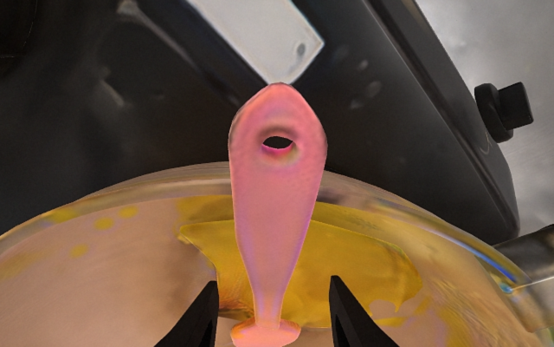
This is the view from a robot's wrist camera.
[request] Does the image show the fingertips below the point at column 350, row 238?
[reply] Yes.
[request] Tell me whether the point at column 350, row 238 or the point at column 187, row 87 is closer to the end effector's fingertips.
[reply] The point at column 350, row 238.
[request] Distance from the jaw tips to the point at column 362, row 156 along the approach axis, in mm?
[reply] Roughly 100 mm.
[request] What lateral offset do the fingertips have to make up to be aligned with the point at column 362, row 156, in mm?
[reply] 61 mm to the right.
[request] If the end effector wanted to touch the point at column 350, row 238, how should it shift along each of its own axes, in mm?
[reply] 47 mm to the right, 19 mm down, 52 mm forward.
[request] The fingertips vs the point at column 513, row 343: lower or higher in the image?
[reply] Higher.
